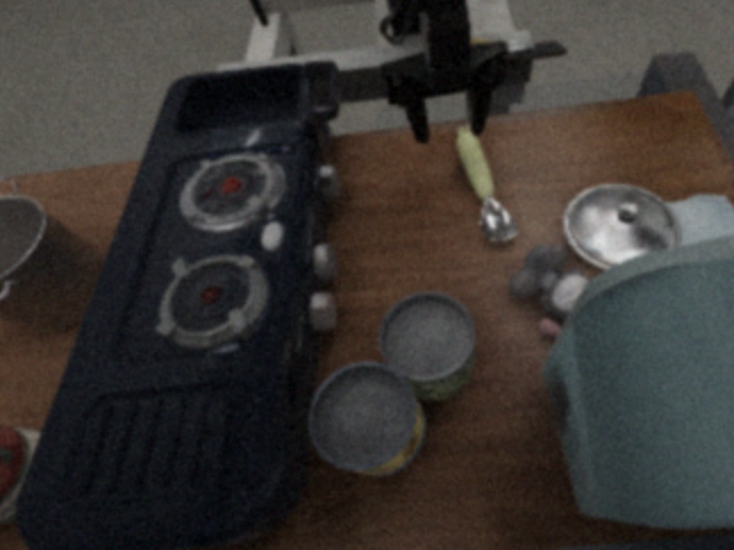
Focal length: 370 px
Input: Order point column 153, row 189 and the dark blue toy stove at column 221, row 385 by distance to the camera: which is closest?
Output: dark blue toy stove at column 221, row 385
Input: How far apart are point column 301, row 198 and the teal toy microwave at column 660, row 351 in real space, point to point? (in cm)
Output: 28.4
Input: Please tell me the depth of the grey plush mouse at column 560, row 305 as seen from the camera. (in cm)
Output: 24.9
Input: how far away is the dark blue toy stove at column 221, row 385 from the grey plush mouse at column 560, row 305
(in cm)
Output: 23.9
